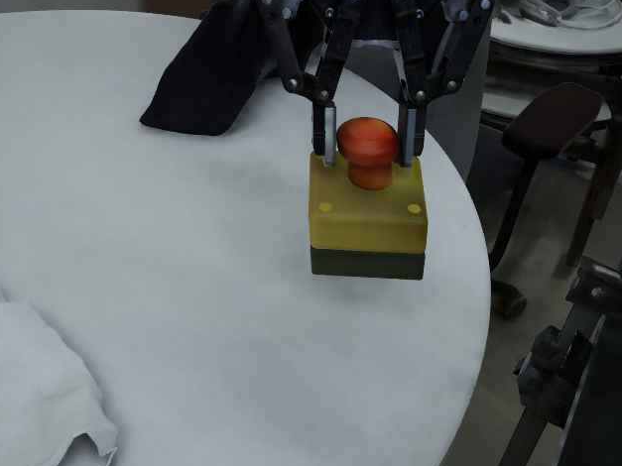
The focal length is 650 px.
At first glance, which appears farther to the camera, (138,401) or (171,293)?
(171,293)

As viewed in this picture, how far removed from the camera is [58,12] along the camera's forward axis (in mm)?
948

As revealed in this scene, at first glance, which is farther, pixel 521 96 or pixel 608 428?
pixel 521 96

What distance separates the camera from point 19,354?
45.6 cm

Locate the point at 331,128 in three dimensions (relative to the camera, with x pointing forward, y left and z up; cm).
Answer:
(38.8, -1.2, 6.2)

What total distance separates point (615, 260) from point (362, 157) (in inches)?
60.50

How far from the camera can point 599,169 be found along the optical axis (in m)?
1.504

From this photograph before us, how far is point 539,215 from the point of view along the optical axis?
72.31 inches

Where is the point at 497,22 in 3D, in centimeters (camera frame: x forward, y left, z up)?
(138.5, -39.6, 44.7)

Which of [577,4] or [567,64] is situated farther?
[577,4]

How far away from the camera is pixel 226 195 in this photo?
25.59 inches

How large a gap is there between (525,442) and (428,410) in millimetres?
87

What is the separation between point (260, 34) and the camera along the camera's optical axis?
698 millimetres

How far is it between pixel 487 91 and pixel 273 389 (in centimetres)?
120.4

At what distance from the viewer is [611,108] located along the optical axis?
4.579ft

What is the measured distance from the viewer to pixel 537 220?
1820 millimetres

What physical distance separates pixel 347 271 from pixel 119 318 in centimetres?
20.9
